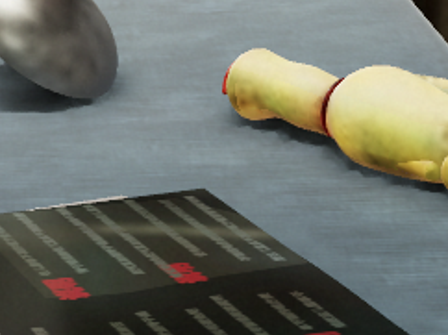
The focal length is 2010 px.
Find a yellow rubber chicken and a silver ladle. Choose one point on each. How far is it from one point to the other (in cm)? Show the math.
Yellow rubber chicken: at (411, 106), depth ≈ 63.4 cm
Silver ladle: at (21, 10), depth ≈ 71.6 cm
Difference across the image ≈ 12.5 cm
Depth difference = 71.6 − 63.4 = 8.2 cm
Straight-line distance = √(difference across the image² + depth difference²) = √(12.5² + 8.2²) = 14.9 cm
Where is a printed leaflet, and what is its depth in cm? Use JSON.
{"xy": [210, 276], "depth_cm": 55.2}
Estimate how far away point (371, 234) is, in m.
0.593
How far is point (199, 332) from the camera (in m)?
0.517
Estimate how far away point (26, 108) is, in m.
0.717
